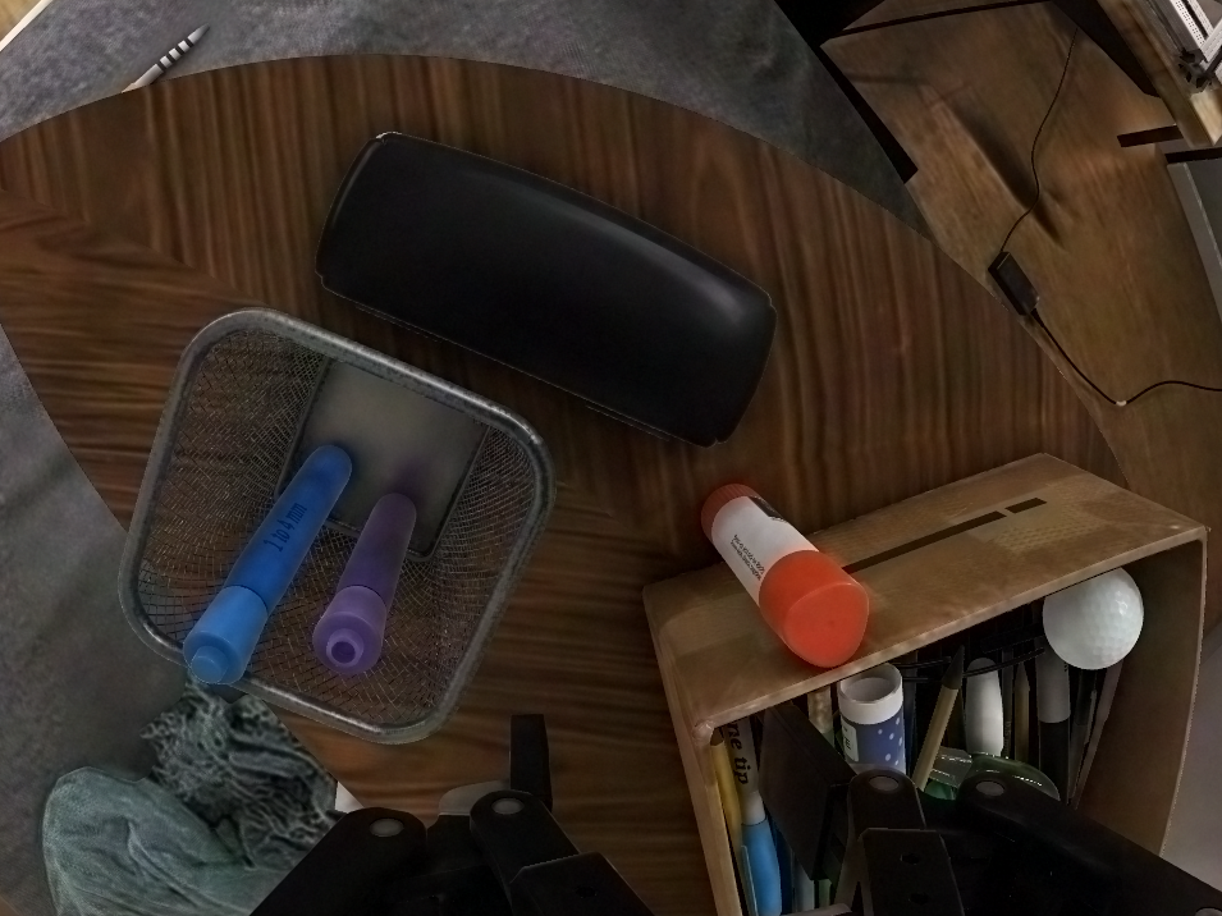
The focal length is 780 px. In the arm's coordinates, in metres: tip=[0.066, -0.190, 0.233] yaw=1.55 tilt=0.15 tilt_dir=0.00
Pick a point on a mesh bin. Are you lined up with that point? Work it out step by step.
Mesh bin: pixel (424, 426)
Going straight down, the gripper lands at: (586, 531)
Gap right in the picture ≈ -0.062 m
Gap up in the picture ≈ 0.043 m
Picture right, in the arm's axes = (cos(yaw), sin(yaw)) = (cos(1.55), sin(1.55)) = (0.021, 1.000)
Picture up, in the arm's axes = (-sin(yaw), cos(yaw)) = (-1.000, 0.021)
Move = gap right × picture right + gap up × picture up = -0.062 × (0.021, 1.000) + 0.043 × (-1.000, 0.021) = (-0.044, -0.061) m
New position = tip + move = (0.066, -0.190) + (-0.044, -0.061) = (0.022, -0.251) m
Length of the move = √((-0.044)² + (-0.061)²) = 0.075 m
Lined up (within 0.02 m)? 0.075 ≥ 0.02, so no
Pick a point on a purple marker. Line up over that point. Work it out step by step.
Purple marker: pixel (378, 557)
Going straight down, the gripper lands at: (586, 531)
Gap right in the picture ≈ -0.069 m
Gap up in the picture ≈ 0.017 m (as if seen from straight overhead; perspective puts the point's pixel below the landing spot)
Picture right, in the arm's axes = (cos(yaw), sin(yaw)) = (cos(1.55), sin(1.55)) = (0.021, 1.000)
Picture up, in the arm's axes = (-sin(yaw), cos(yaw)) = (-1.000, 0.021)
Move = gap right × picture right + gap up × picture up = -0.069 × (0.021, 1.000) + 0.017 × (-1.000, 0.021) = (-0.018, -0.069) m
New position = tip + move = (0.066, -0.190) + (-0.018, -0.069) = (0.048, -0.259) m
Length of the move = √((-0.018)² + (-0.069)²) = 0.071 m
Lined up before moving (within 0.02 m)? 0.071 ≥ 0.02, so no
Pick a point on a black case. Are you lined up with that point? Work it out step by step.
Black case: pixel (552, 261)
Going straight down, the gripper lands at: (586, 531)
Gap right in the picture ≈ -0.015 m
Gap up in the picture ≈ 0.103 m
Picture right, in the arm's axes = (cos(yaw), sin(yaw)) = (cos(1.55), sin(1.55)) = (0.021, 1.000)
Picture up, in the arm's axes = (-sin(yaw), cos(yaw)) = (-1.000, 0.021)
Move = gap right × picture right + gap up × picture up = -0.015 × (0.021, 1.000) + 0.103 × (-1.000, 0.021) = (-0.103, -0.013) m
New position = tip + move = (0.066, -0.190) + (-0.103, -0.013) = (-0.037, -0.203) m
Length of the move = √((-0.103)² + (-0.013)²) = 0.104 m
Lined up (within 0.02 m)? 0.104 ≥ 0.02, so no
